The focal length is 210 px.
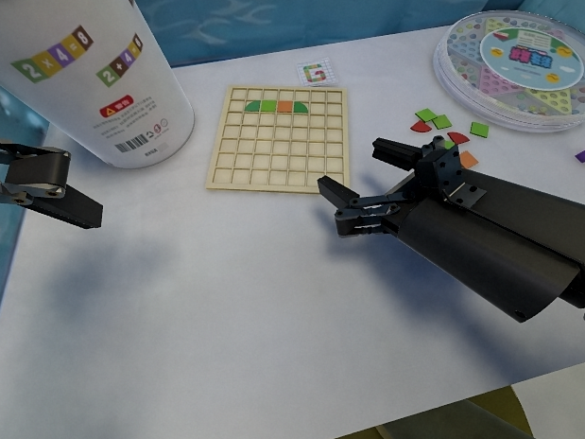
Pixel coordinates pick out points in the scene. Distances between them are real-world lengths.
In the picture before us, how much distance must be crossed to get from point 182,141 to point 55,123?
144 millimetres

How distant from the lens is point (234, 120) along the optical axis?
14.78 inches

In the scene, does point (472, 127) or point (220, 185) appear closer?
point (220, 185)

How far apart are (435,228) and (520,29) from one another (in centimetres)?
55.1

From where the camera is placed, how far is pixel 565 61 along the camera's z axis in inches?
14.92

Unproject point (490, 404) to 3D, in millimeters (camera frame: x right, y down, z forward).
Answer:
(497, 464, 540)

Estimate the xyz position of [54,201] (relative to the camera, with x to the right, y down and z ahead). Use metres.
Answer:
(-0.171, -0.013, 0.152)

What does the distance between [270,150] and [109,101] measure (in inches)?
8.09

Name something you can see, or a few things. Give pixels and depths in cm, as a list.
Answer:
- beige grid board (249, 159): 34.6 cm

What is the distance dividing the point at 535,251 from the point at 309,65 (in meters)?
0.45

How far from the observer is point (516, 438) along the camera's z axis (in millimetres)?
264

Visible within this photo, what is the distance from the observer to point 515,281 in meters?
0.13

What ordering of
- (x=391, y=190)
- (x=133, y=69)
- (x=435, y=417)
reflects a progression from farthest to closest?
(x=435, y=417), (x=133, y=69), (x=391, y=190)

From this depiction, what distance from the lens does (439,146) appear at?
229 mm

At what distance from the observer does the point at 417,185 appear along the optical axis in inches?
8.11

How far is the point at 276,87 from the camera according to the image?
0.40 metres

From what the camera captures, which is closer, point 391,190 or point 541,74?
point 391,190

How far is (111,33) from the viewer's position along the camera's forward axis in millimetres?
214
